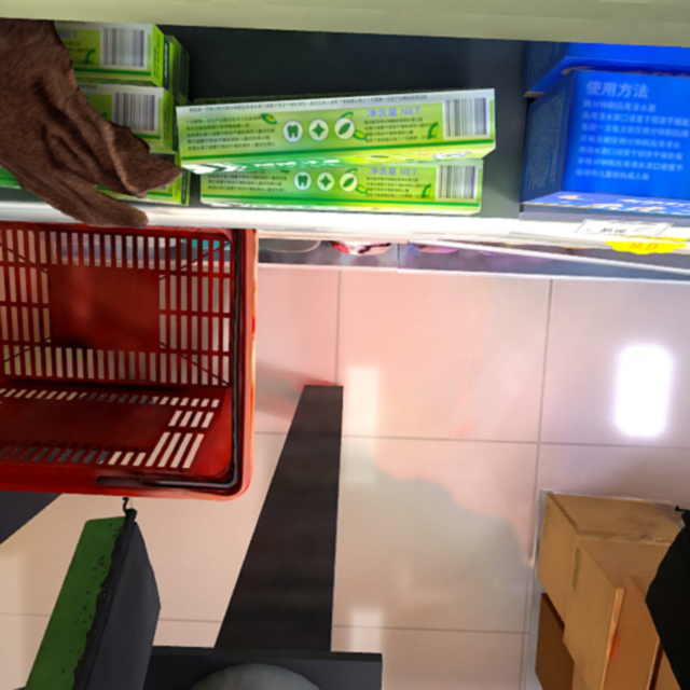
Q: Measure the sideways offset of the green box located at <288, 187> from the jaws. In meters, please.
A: left by 0.048
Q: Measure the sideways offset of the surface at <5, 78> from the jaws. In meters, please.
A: left by 0.198
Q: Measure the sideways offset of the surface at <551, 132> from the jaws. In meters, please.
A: right by 0.119
